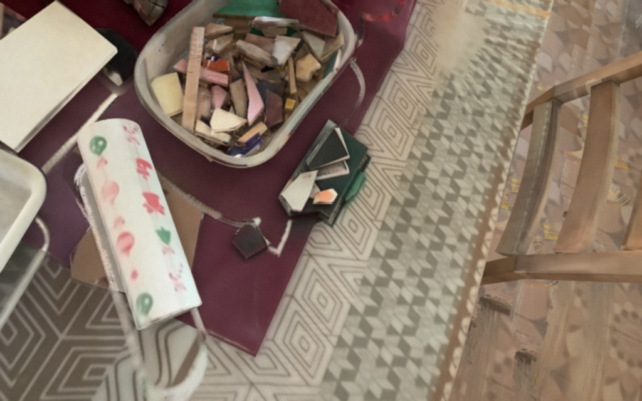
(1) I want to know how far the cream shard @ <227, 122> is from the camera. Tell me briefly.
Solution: The depth of the cream shard @ <227, 122> is 48.0 cm.
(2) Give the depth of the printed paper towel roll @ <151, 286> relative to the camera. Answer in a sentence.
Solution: The camera's distance to the printed paper towel roll @ <151, 286> comes out to 38.6 cm.
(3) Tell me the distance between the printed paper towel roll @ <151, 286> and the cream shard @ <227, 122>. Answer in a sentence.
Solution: distance from the printed paper towel roll @ <151, 286> to the cream shard @ <227, 122> is roughly 20.7 cm
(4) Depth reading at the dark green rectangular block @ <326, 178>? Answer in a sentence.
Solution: The dark green rectangular block @ <326, 178> appears at a camera distance of 52.8 cm.
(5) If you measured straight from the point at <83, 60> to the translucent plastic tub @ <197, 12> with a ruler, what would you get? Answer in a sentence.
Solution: The 3D distance between the point at <83, 60> and the translucent plastic tub @ <197, 12> comes to 14.8 cm.
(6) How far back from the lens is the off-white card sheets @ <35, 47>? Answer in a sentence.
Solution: Relative to the camera, the off-white card sheets @ <35, 47> sit at a depth of 44.4 cm.
